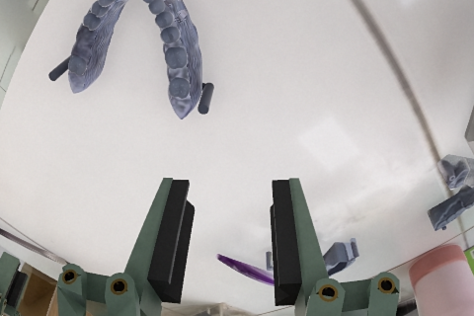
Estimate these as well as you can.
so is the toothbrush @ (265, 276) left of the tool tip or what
no
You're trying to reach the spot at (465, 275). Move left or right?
right
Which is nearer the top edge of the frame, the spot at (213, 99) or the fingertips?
the spot at (213, 99)
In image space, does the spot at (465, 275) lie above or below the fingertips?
below
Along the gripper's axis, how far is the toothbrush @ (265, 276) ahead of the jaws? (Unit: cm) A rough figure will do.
4 centimetres
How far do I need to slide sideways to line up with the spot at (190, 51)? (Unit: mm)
left 18 millimetres
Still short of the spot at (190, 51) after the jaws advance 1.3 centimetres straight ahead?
yes
